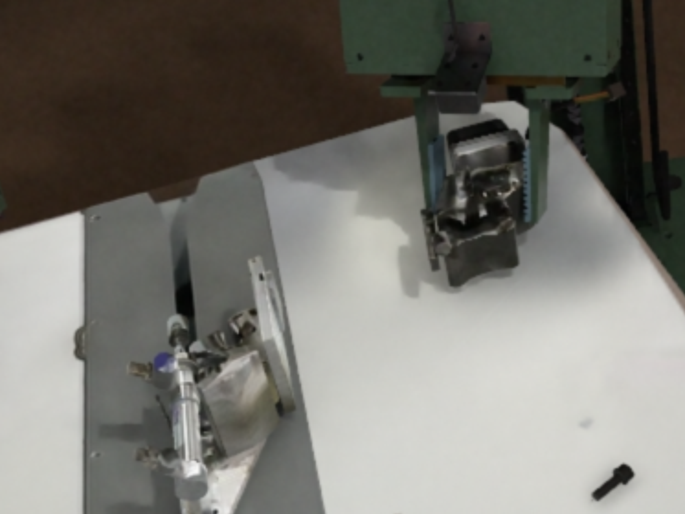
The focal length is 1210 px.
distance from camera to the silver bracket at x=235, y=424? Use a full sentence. The silver bracket at x=235, y=424 has a depth from the camera of 65.6 cm.
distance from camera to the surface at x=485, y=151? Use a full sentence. The surface at x=485, y=151 has a depth from the camera of 73.3 cm.
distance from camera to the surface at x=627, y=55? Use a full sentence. The surface at x=627, y=55 has a depth from the camera of 129.8 cm.
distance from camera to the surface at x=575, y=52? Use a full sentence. The surface at x=575, y=52 has a depth from the camera of 66.9 cm.
